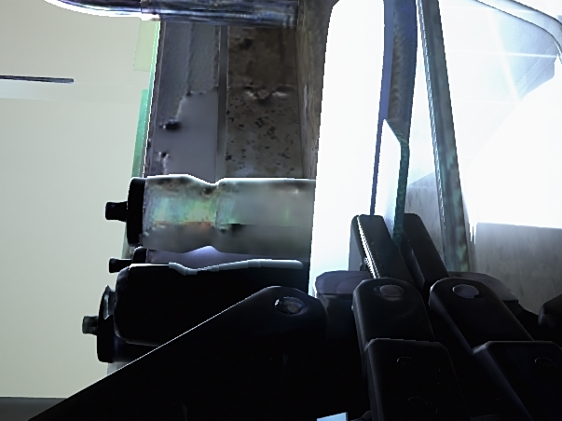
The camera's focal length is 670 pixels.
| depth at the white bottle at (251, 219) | 67.0 cm |
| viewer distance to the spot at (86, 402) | 9.0 cm |
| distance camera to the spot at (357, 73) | 21.7 cm |
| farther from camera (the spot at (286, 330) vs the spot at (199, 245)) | The spot at (199, 245) |
